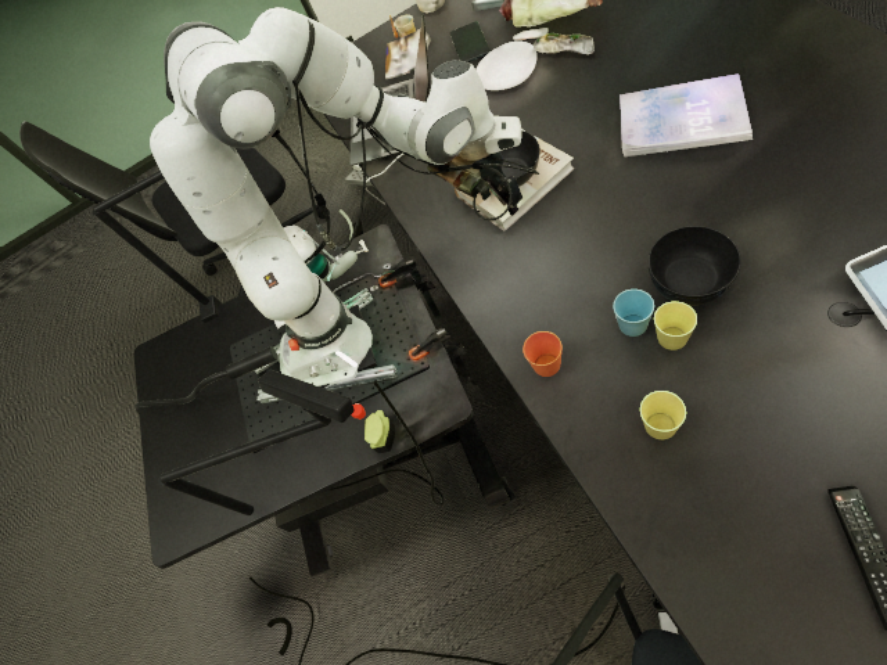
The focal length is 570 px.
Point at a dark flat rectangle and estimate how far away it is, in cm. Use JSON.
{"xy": [464, 38], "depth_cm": 180.8}
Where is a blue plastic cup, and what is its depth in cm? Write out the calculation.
Pixel: (627, 311)
Edge pixels: (634, 289), (634, 336)
Span in pixels = 336 - 289 = 47 px
Physical span ≈ 9.5 cm
Distance from the camera = focal length · physical span / span in pixels = 570 · 9.5 / 47 = 115.2 cm
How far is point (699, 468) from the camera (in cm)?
103.7
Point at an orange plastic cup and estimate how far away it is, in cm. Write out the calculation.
Pixel: (549, 352)
Edge pixels: (542, 331), (542, 376)
Span in pixels = 376 - 331 = 45 px
Physical span ≈ 9.3 cm
Distance from the camera = focal length · physical span / span in pixels = 570 · 9.3 / 45 = 117.8 cm
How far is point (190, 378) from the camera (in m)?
1.43
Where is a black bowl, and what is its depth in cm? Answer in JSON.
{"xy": [678, 268], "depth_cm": 121.8}
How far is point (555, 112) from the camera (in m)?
1.56
